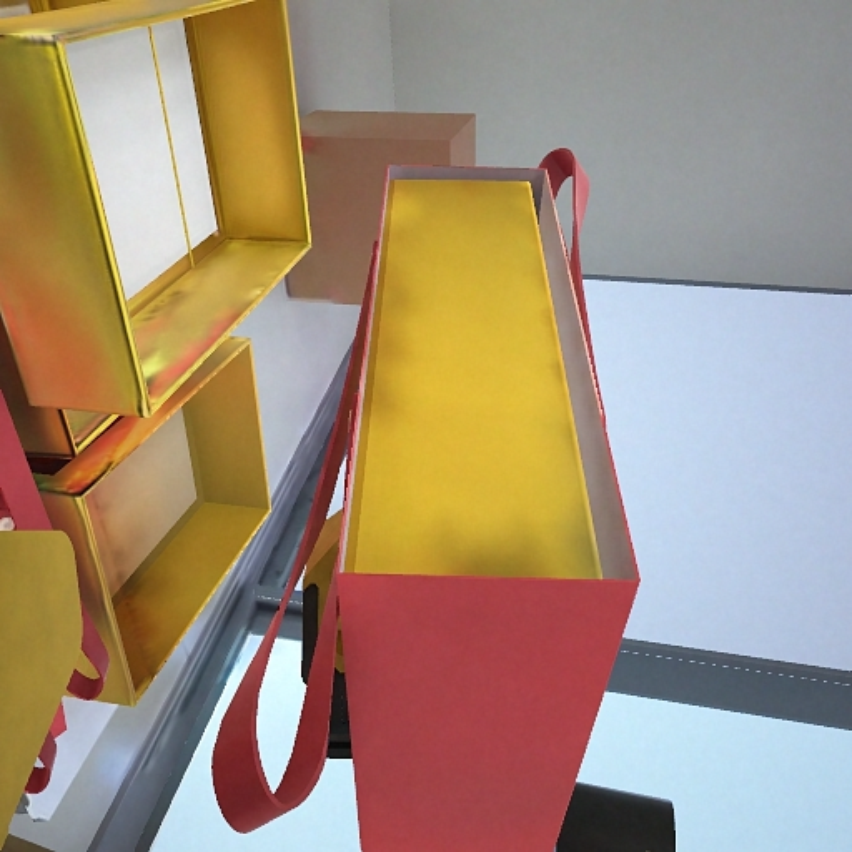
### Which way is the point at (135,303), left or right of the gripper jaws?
left

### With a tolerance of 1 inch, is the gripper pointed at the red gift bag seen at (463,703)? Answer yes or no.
no

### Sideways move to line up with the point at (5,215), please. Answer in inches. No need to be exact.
left by 6 inches

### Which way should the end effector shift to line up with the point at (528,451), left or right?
right

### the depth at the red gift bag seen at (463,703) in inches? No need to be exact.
roughly 7 inches

